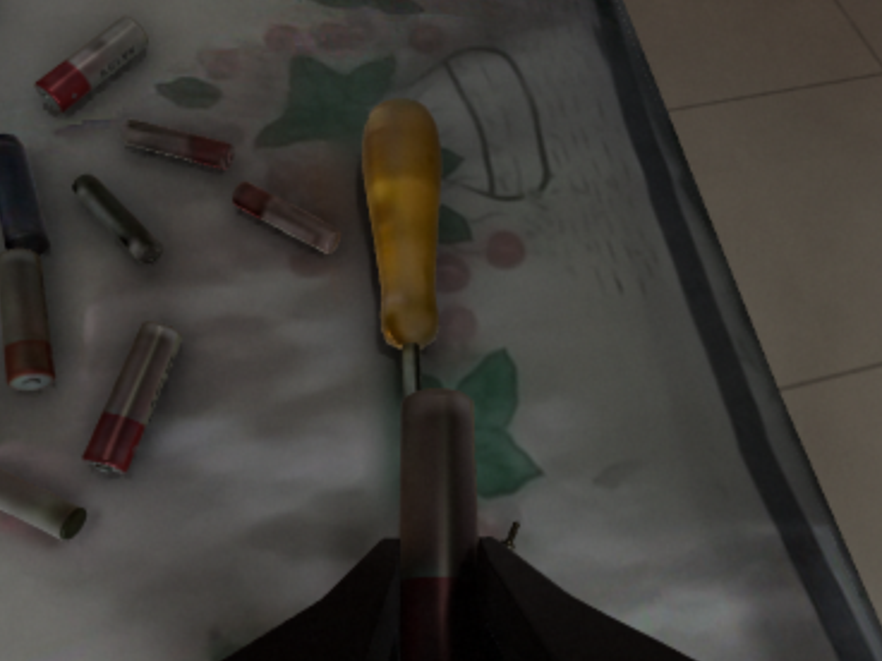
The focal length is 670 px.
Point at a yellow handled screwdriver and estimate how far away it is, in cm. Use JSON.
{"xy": [396, 209], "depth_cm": 23.4}
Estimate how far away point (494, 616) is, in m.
0.089
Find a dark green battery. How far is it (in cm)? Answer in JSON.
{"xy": [135, 228], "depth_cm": 24.2}
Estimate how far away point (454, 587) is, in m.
0.107
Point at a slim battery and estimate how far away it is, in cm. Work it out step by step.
Location: (197, 149)
Edge pixels: (120, 129), (234, 157)
Size in the image = √((234 - 120)² + (157 - 129)²) = 117 px
Actual size ≈ 4.6 cm
Distance = focal length × actual size / size in the image = 670 × 4.6 / 117 = 26.3 cm
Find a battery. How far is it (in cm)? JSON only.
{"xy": [34, 336], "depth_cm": 22.1}
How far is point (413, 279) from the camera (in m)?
0.228
